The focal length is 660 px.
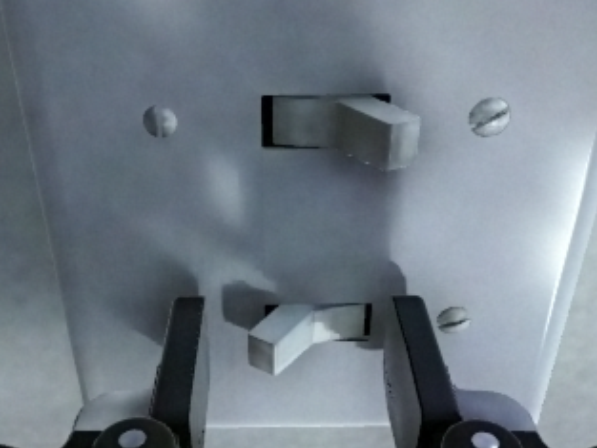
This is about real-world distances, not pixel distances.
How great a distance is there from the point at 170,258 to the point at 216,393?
38 millimetres

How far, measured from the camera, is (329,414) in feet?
0.517

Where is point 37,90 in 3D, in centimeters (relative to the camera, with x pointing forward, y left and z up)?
(12.0, 4.7, 2.4)

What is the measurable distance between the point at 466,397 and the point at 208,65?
0.073 meters

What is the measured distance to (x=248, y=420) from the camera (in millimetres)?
158

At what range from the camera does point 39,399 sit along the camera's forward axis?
0.159 meters

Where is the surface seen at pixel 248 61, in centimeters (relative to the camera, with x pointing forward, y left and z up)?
(11.9, 0.9, 2.8)

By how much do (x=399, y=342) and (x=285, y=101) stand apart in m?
0.050

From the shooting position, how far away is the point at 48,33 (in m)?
0.116

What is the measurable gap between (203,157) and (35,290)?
5.2cm

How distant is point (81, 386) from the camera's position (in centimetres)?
15.4

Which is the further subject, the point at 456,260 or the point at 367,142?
the point at 456,260

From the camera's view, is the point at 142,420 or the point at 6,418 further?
the point at 6,418

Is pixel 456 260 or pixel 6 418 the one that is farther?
pixel 6 418

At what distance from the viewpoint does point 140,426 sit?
9.7cm

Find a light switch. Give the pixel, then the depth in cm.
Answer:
(353,132), 11.9 cm

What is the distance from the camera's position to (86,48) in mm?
117

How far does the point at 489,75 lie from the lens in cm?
12.2
